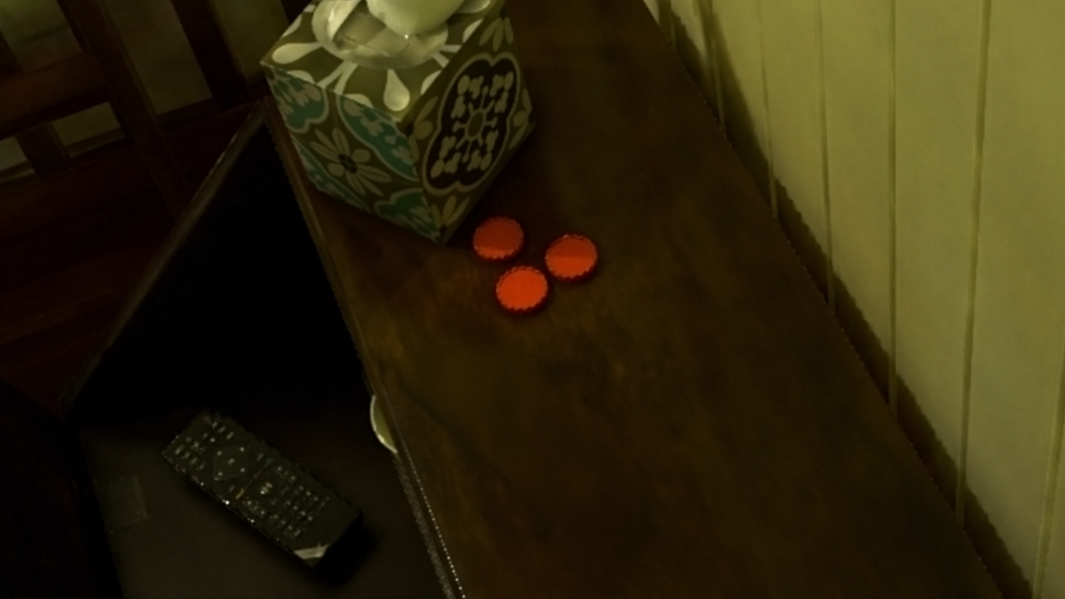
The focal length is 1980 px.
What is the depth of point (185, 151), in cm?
209.6
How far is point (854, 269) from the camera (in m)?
1.192
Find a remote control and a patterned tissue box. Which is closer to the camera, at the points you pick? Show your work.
Remote control: at (227, 450), depth ~ 147.8 cm
Patterned tissue box: at (411, 146), depth ~ 118.9 cm
Compare the depths: 118.9 < 147.8
Answer: patterned tissue box
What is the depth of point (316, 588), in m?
1.427
